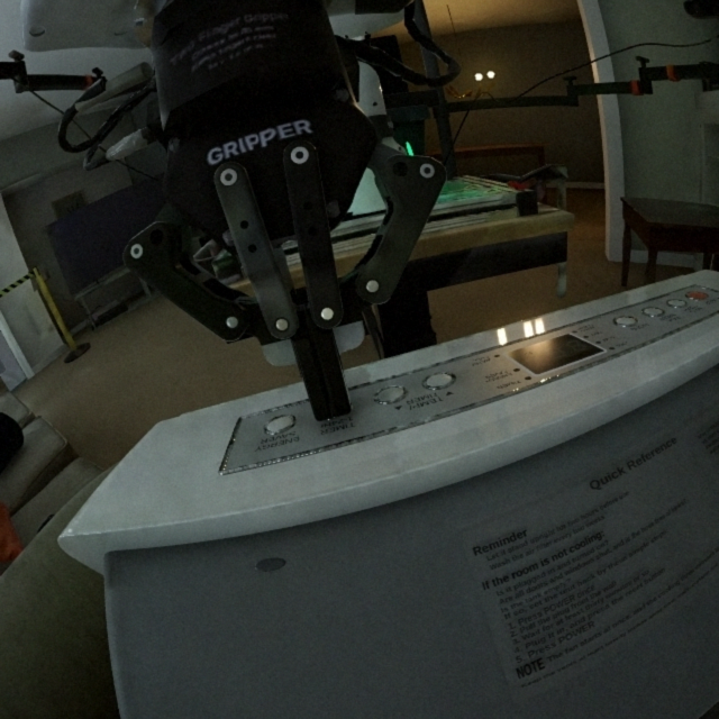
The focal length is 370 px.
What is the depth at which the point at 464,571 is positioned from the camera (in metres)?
0.101

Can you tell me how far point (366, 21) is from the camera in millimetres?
364

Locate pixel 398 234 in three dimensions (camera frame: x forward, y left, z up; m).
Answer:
(0.127, -0.014, 0.045)

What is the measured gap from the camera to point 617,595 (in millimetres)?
83

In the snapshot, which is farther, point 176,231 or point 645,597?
point 176,231

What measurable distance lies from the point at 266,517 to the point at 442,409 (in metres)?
0.076

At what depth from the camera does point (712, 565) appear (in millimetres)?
75

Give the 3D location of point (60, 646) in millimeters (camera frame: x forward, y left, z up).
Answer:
(169, 250, -240)

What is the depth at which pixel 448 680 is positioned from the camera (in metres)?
0.079

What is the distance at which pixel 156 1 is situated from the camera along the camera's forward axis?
0.076m

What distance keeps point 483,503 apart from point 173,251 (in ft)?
0.469

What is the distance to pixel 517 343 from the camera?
0.589 feet

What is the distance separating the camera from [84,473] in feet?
2.435

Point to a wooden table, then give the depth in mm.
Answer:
(671,224), 1073 mm

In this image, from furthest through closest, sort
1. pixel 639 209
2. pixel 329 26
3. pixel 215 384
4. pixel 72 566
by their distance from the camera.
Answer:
pixel 215 384
pixel 639 209
pixel 72 566
pixel 329 26

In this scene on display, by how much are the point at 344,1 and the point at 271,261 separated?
20.4 cm

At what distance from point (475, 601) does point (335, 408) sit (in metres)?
0.091

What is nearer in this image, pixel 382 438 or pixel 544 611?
pixel 544 611
